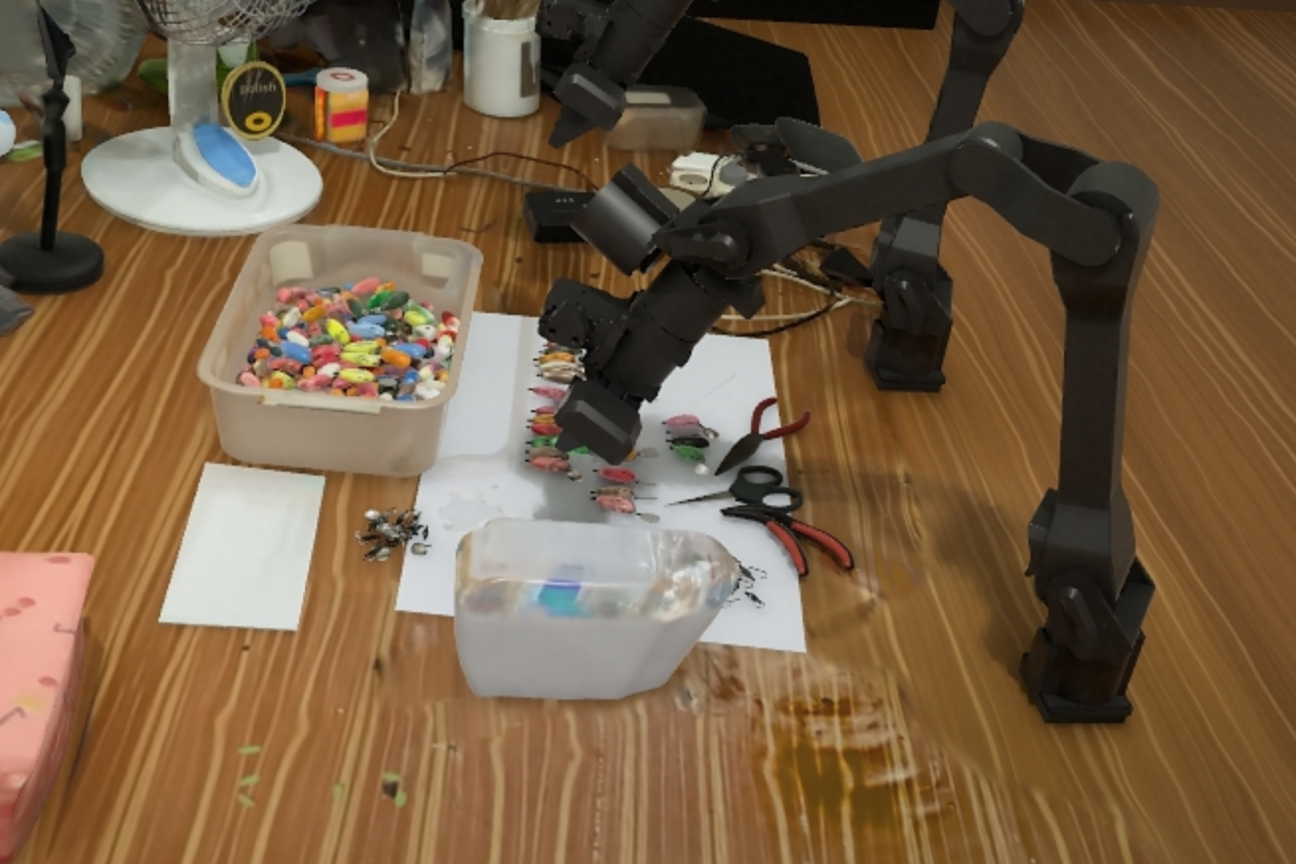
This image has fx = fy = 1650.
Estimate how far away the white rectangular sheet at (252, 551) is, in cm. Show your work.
Actual size ≈ 10.4 cm
Edge pixels: (182, 539), (310, 562)
Apparent size = √((310 − 182)² + (562 − 539)²) = 130 px
Depth = focal length × actual size / apparent size = 1650 × 10.4 / 130 = 132.0 cm
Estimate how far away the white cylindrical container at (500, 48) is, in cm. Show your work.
Actual size ≈ 9.5 cm
Edge pixels: (464, 56), (539, 56)
Apparent size = 539 − 464 = 75 px
Depth = focal length × actual size / apparent size = 1650 × 9.5 / 75 = 209.0 cm
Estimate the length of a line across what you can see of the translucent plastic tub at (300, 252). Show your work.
Actual size ≈ 21.6 cm
Edge pixels: (210, 335), (463, 359)
Apparent size = √((463 − 210)² + (359 − 335)²) = 254 px
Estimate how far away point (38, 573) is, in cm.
110.7
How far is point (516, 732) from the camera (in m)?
1.15
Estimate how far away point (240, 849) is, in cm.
103.8
